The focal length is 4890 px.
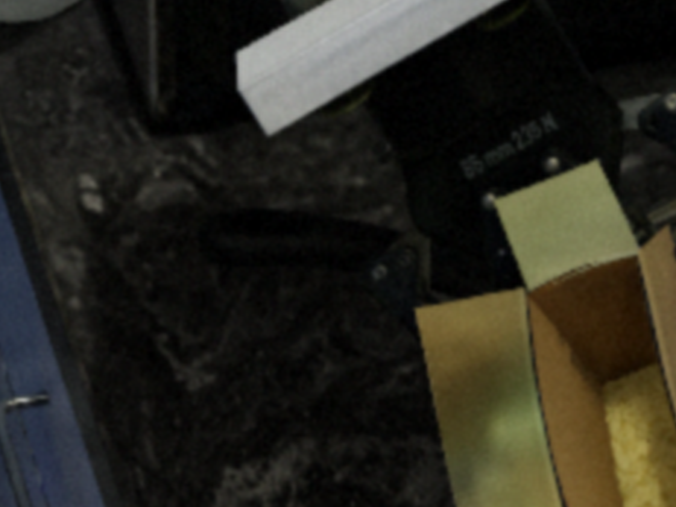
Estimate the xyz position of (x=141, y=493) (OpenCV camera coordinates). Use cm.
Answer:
(-8.0, 9.8, 200.3)

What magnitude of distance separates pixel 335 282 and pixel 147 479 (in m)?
0.14

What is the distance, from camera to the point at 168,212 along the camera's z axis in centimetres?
213.9

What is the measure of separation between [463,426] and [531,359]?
3.9 cm

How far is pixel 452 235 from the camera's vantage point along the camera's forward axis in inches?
68.60

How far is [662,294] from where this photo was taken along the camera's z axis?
5.472ft

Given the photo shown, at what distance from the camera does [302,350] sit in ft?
6.79

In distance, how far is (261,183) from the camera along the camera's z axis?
7.066 ft

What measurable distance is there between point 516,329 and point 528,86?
0.304 feet

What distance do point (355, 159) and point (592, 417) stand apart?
0.45 meters

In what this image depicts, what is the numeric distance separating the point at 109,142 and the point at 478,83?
48.9 cm

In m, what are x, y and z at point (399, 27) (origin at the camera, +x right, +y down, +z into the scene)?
(0.021, -0.076, 1.649)

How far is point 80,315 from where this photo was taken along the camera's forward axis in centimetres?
208.7

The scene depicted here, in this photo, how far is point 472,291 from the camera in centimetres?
193.7

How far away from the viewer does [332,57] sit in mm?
1653

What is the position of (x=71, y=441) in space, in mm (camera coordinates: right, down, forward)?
(-119, 84, 2186)

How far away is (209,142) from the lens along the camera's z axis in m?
2.17
